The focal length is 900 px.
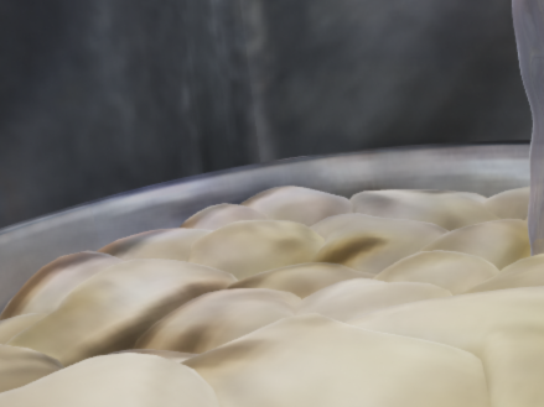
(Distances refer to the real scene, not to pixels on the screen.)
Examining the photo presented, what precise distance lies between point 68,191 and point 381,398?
28.2cm

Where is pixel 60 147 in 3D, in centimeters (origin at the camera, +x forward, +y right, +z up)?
(40.0, -9.6, 2.5)

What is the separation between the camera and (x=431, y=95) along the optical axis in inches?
17.82

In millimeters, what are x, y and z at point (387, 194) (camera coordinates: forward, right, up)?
(337, 43, 3)

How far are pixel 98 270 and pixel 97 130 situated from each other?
15.1cm

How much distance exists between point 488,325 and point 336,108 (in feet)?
1.072

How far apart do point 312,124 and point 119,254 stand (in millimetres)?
219

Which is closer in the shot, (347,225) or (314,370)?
(314,370)

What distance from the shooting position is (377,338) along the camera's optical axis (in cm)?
17.2

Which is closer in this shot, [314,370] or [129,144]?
[314,370]

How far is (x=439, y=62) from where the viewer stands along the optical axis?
1.460 ft

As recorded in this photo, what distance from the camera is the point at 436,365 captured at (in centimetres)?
15.9

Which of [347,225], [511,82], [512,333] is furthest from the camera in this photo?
[511,82]

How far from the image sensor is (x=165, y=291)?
26.4cm

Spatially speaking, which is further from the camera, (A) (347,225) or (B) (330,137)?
(B) (330,137)

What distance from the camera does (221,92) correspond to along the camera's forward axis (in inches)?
19.39

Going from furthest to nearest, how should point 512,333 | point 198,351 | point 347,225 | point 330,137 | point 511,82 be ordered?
point 330,137
point 511,82
point 347,225
point 198,351
point 512,333

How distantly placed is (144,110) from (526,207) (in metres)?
0.212

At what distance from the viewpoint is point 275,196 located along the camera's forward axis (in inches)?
13.64

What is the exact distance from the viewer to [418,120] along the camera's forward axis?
1.512 feet

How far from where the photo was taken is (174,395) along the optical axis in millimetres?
155

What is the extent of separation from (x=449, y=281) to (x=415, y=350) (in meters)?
0.087

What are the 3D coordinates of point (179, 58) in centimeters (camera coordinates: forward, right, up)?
(46.2, -4.8, 7.5)
